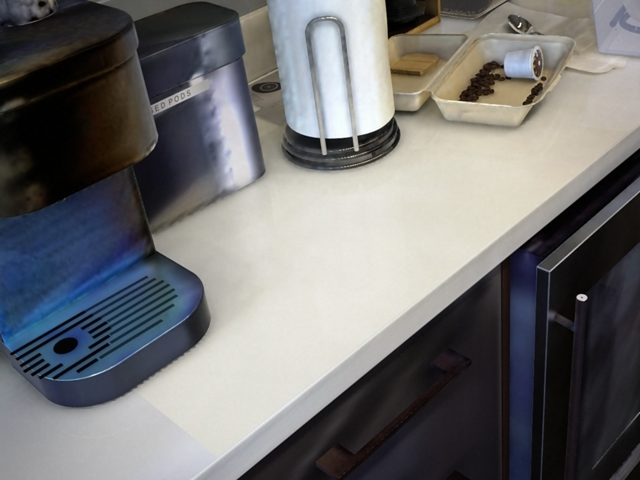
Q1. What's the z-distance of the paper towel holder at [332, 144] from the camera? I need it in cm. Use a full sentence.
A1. Measured from the camera, the paper towel holder at [332, 144] is 111.5 centimeters away.

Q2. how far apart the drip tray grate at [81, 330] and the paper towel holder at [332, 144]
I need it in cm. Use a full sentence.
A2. The distance of the drip tray grate at [81, 330] from the paper towel holder at [332, 144] is about 43.6 centimeters.

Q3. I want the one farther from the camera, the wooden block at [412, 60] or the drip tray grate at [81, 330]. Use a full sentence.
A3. Of the wooden block at [412, 60] and the drip tray grate at [81, 330], the one sitting further away is the wooden block.

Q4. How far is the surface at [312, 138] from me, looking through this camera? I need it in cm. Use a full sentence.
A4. Seen from the camera, the surface at [312, 138] lies at a depth of 113.5 centimeters.

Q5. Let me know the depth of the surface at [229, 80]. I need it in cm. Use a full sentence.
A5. The surface at [229, 80] is at a depth of 102.7 centimeters.

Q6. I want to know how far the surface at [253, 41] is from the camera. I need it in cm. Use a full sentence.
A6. The range from the camera to the surface at [253, 41] is 136.2 centimeters.

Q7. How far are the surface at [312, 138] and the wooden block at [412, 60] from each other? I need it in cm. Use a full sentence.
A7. The real-world distance between the surface at [312, 138] and the wooden block at [412, 60] is approximately 29.7 centimeters.

